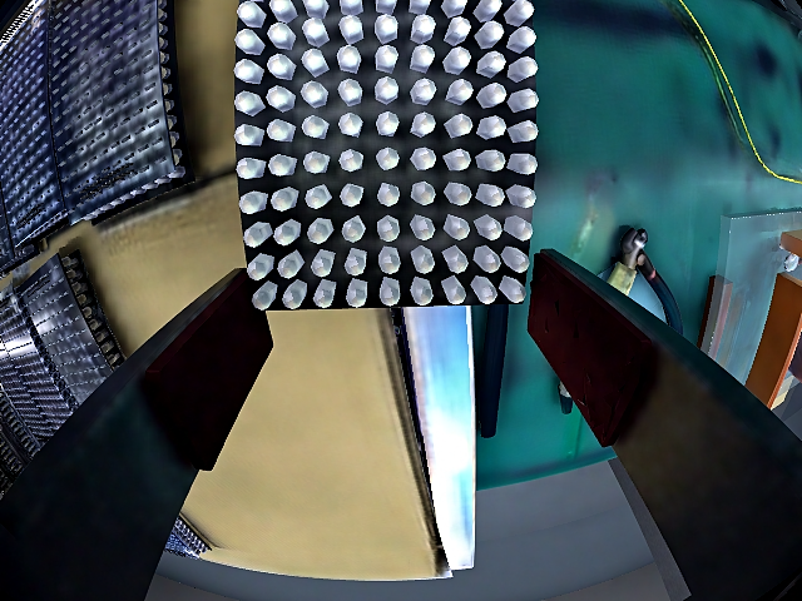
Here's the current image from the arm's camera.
* **the pliers at column 619, row 274 forward offset from fingertips along the gripper's pointing direction (mm):** 65
* **the rectangular module at column 67, row 314 offset from gripper (L/R) (mm; count right as positive):** -173
* **remaining stroke from the gripper tips to the rectangular module at column 67, row 314 (mm):** 36
* **the pliers at column 619, row 274 horizontal side vs hand:** right
* **Tool tip up/down in camera frame to the rectangular module at column 67, row 314:** down
